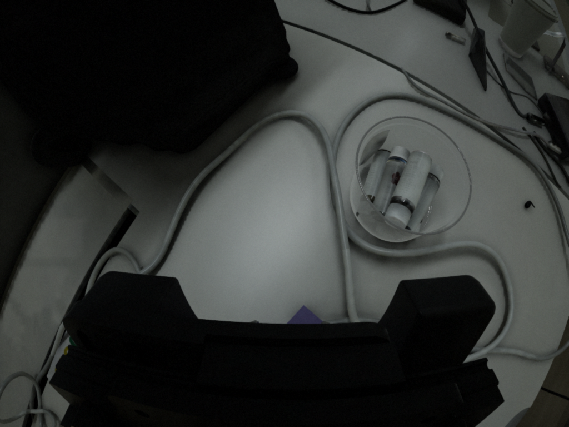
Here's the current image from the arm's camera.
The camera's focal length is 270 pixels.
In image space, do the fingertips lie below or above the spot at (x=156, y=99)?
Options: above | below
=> below
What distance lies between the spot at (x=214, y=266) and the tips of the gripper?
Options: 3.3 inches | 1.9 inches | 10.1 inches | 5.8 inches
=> 5.8 inches
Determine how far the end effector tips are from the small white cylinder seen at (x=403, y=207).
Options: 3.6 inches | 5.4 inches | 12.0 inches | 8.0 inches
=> 5.4 inches
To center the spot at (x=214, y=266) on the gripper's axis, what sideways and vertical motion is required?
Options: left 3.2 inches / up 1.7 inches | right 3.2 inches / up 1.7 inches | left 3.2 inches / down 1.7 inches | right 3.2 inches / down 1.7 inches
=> left 3.2 inches / down 1.7 inches
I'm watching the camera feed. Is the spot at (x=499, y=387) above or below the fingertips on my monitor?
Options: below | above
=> below
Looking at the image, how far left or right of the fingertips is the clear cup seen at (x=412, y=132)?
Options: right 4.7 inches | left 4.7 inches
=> right 4.7 inches
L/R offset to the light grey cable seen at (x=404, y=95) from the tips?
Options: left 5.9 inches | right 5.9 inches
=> right 5.9 inches
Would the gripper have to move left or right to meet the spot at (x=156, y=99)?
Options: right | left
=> left
